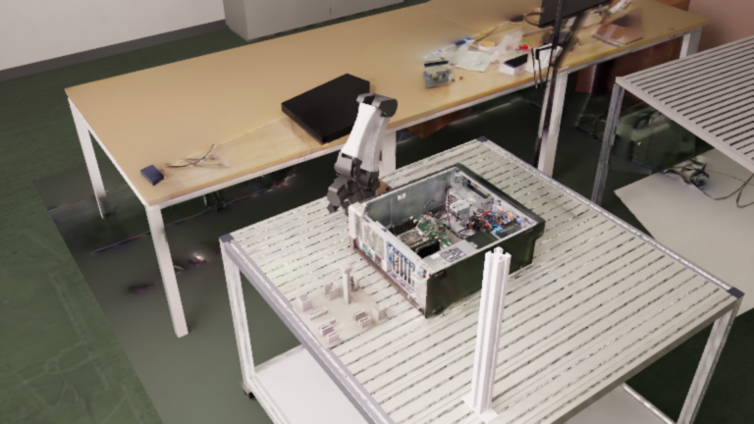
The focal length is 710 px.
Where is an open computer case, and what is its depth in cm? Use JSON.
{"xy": [442, 265], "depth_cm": 205.0}
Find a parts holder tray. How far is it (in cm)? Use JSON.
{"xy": [319, 314], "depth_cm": 210.5}
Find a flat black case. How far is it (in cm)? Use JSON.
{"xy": [325, 109], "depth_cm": 326.6}
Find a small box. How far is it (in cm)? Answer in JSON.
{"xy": [434, 74], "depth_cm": 361.2}
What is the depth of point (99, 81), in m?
3.61
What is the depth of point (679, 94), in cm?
331.6
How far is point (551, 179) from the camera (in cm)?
272.4
